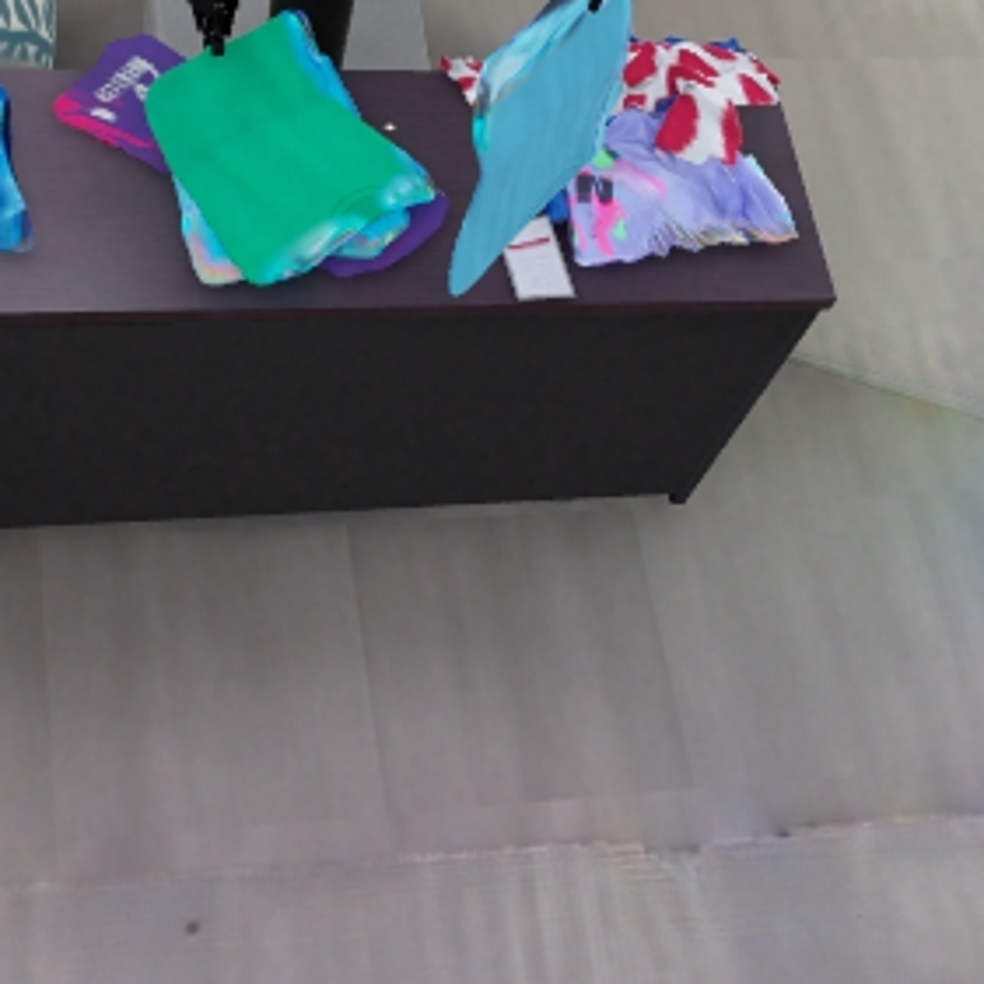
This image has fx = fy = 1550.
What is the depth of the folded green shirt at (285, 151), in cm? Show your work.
True size: about 30.3 cm
Endpoints: (222, 56), (345, 241)
Size in the image = sqrt((345 - 222)^2 + (241 - 56)^2) = 222 px
Depth = focal length * true size / size in the image = 1550 * 30.3 / 222 = 211.6 cm
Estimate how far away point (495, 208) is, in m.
1.821
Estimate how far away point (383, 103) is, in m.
2.162
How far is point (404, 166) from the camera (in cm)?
207.8
